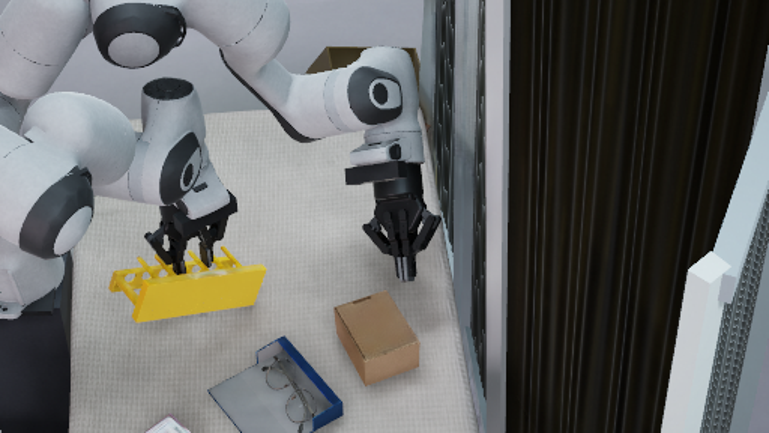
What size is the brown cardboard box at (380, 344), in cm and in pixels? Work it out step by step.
Actual span: about 12.6 cm
Edge pixels: (363, 297), (392, 375)
Span in pixels = sqrt((392 - 363)^2 + (375 - 297)^2) = 83 px
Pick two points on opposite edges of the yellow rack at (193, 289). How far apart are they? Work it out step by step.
Actual span: about 22.4 cm
Edge pixels: (123, 291), (267, 269)
Span in pixels = sqrt((267 - 123)^2 + (291 - 269)^2) = 146 px
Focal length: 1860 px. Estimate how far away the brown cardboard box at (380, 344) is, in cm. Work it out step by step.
Distance = focal length * actual span / span in pixels = 1860 * 12.6 / 83 = 282.4 cm
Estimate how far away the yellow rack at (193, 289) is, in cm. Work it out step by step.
Distance = focal length * actual span / span in pixels = 1860 * 22.4 / 146 = 285.4 cm
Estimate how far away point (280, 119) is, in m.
2.769
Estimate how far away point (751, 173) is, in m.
1.572
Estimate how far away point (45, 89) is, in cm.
259.1
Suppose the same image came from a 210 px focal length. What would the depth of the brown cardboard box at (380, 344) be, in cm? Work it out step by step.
Distance = focal length * actual span / span in pixels = 210 * 12.6 / 83 = 31.9 cm
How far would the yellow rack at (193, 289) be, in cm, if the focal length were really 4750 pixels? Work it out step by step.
Distance = focal length * actual span / span in pixels = 4750 * 22.4 / 146 = 728.8 cm
